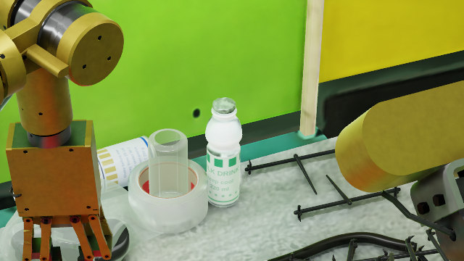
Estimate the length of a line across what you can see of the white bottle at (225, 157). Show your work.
Real size: about 4.4 cm
Endpoints: (206, 157), (239, 157)
Size in pixels = 239 - 206 = 33 px
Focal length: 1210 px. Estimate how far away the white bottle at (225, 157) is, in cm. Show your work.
Depth = focal length * real size / size in pixels = 1210 * 4.4 / 33 = 161.3 cm
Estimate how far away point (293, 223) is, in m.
1.610
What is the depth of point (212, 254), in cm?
155.8
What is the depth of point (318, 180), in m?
1.685
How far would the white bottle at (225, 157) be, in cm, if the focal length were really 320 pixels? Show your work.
Depth = focal length * real size / size in pixels = 320 * 4.4 / 33 = 42.7 cm
